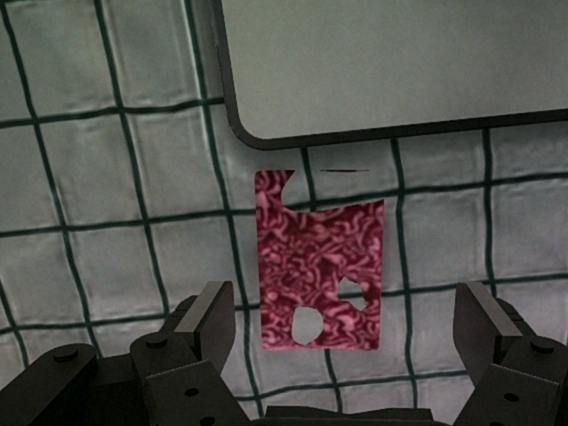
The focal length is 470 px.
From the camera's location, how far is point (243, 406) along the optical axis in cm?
23.7

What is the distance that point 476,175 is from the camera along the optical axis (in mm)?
198

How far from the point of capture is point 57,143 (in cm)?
21.2

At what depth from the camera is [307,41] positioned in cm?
18.7

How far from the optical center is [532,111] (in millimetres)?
184

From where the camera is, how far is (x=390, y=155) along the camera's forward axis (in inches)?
7.83

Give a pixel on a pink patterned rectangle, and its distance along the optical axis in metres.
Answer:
(318, 254), 0.213 metres

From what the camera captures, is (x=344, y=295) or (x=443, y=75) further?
(x=344, y=295)

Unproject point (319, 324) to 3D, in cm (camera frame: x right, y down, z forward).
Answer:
(1.7, 5.3, 22.1)

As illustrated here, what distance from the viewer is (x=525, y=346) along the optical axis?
10.2 centimetres

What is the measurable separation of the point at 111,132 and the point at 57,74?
3.1 centimetres

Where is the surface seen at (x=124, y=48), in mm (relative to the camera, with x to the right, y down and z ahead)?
(-64, -67, 201)

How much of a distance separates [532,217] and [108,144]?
0.615 feet

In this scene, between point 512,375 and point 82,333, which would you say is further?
point 82,333

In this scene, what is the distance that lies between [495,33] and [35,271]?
224 mm

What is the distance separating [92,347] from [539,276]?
18.7 centimetres

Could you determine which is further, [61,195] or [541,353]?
[61,195]

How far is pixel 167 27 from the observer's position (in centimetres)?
19.6
